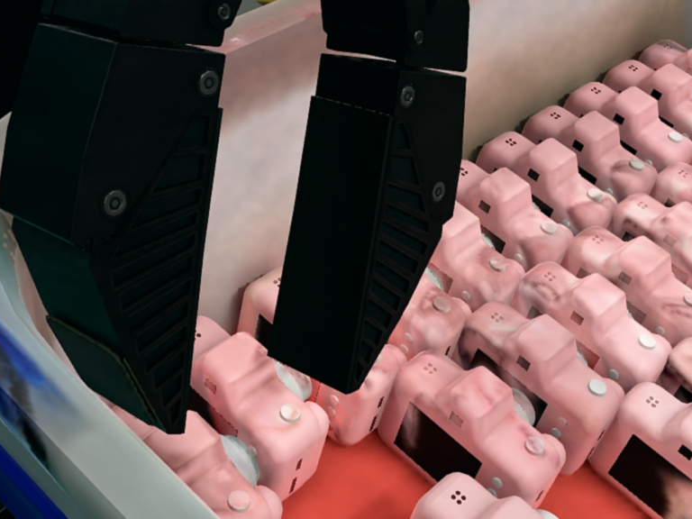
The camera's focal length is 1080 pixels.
Not the pixel distance, the real one: how far is pixel 444,58 from pixel 611,212, in mm? Reply in plain English.

It comes to 373 mm.

From the camera, how far is pixel 444,58, in mm? Reply in plain English.

Depth: 241 mm.

How far back from the lens is pixel 375,206, in mm? Reply in plain English.

238 mm or so.

Pixel 363,165 — depth, in mm? Reply in plain English.

About 239 mm.

Can you tell how far pixel 2,122 is from the camera, in mm? Reply in plain English.

Around 373 mm.

Give me the direct distance from pixel 363,165 to pixel 432,177. Measure in mm. Reply in plain English.

Close to 20 mm.

